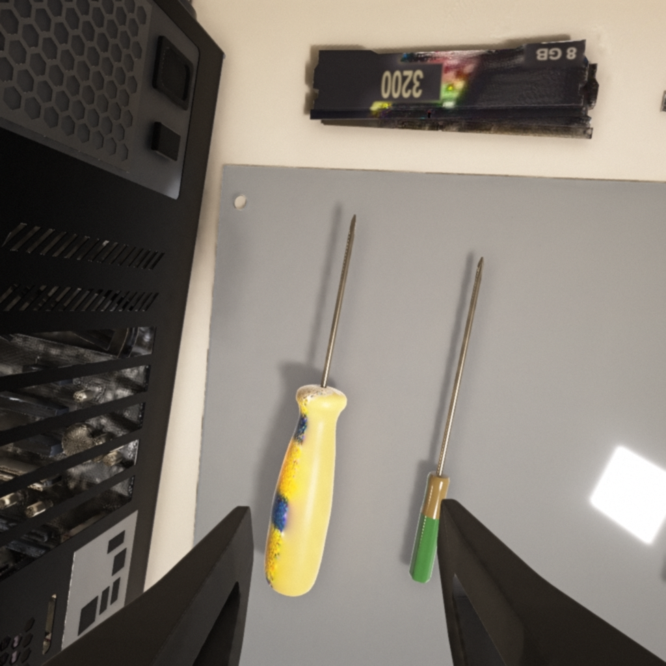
[INFO] the green handled screwdriver at (428, 519) distance (gripper tips) (mm): 162
[INFO] the black ram stick at (415, 76) along-axis offset from the jaw tips (mm): 193
[INFO] end effector aim correction toward the black ram stick at (415, 76) (mm; positive means right and down): [+34, -103]
[INFO] hand move to point (38, 654) (mm; use signs: + is right and down and forward): [-133, +135, +62]
[INFO] forward gripper travel left to point (562, 131) (mm): 178
[INFO] point (577, 120) vertical alignment error from the gripper's centerline, hand camera (mm; count down as positive): -83
[INFO] sideways and up-down end effector shift to point (562, 131) (mm; use signs: + is right and down): [+105, -78]
